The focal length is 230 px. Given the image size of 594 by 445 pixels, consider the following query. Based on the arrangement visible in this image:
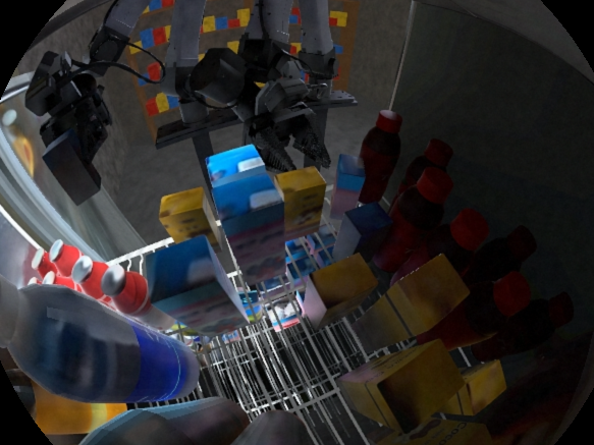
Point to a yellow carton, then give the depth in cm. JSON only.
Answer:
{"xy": [327, 299], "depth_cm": 15.1}

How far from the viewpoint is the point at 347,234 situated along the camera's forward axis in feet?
0.70

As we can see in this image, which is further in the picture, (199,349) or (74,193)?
(199,349)

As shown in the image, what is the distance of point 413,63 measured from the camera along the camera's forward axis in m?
0.20

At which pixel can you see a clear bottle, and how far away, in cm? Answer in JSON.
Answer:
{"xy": [157, 366], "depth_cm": 11.1}

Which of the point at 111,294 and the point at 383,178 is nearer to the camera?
the point at 111,294

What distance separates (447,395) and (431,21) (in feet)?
1.08

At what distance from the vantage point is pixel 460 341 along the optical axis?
0.454 ft

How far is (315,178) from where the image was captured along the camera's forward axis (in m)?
0.23

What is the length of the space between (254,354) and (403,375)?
0.77m

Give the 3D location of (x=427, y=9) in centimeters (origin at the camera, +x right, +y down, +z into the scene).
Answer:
(14.1, -24.0, 14.3)

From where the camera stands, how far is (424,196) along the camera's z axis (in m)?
0.17

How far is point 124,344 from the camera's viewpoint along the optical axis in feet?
0.29

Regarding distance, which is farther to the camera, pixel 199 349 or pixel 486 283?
pixel 199 349

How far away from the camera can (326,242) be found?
38.4 centimetres

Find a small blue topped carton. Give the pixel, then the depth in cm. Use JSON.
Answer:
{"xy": [346, 179], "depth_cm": 24.5}

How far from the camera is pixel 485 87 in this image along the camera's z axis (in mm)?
136

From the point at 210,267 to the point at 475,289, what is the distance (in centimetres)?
19.3

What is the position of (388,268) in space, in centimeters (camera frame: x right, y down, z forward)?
(10.5, 5.2, 24.2)
